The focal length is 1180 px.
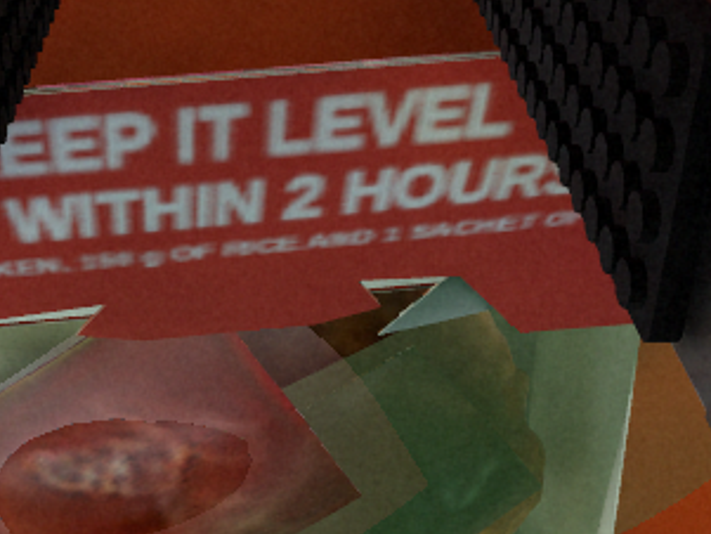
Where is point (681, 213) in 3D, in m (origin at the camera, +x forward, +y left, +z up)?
(0.070, -0.018, 0.003)

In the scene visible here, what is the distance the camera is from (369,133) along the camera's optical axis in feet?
0.401

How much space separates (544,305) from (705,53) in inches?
3.73

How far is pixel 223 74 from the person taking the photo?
0.113 m

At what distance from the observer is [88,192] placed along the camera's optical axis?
0.120 meters

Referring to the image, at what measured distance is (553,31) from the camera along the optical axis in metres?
0.095

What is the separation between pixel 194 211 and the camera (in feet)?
0.414

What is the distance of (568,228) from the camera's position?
14.4 cm

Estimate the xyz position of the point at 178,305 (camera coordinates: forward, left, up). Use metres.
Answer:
(0.142, 0.022, -0.005)

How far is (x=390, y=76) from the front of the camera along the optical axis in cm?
11.7

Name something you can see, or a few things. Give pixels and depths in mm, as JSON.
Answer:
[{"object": "red sauce sachet", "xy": [161, 478], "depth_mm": 235}]

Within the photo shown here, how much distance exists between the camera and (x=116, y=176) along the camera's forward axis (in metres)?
0.119
